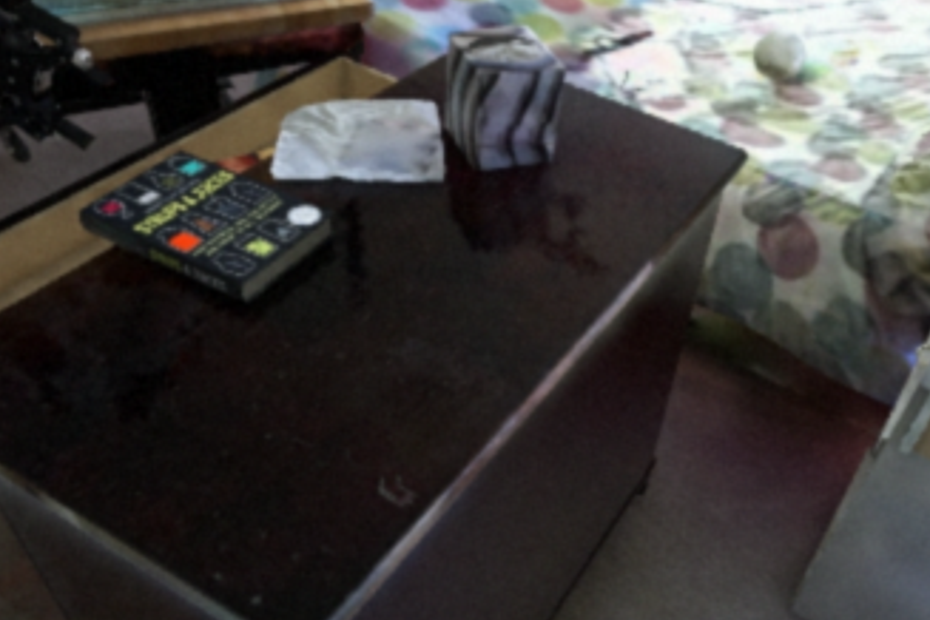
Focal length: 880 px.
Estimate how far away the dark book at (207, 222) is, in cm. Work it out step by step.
Actual size ≈ 22.0 cm
Edge pixels: (119, 186), (299, 261)
Apparent size = √((299 - 119)² + (261 - 186)²) = 195 px
Distance = focal length · actual size / apparent size = 880 · 22.0 / 195 = 99.3 cm
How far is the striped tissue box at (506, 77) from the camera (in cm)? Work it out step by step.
Actual size ≈ 17.6 cm
Edge pixels: (506, 25), (506, 167)
Apparent size = 167 - 25 = 142 px
Distance = focal length · actual size / apparent size = 880 · 17.6 / 142 = 109.1 cm
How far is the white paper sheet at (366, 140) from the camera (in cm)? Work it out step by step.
Actual size ≈ 20.4 cm
Edge pixels: (278, 140), (440, 140)
Apparent size = 440 - 278 = 162 px
Distance = focal length · actual size / apparent size = 880 · 20.4 / 162 = 110.8 cm
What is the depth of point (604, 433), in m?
1.247
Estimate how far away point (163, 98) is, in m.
1.326
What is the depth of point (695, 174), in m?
1.185
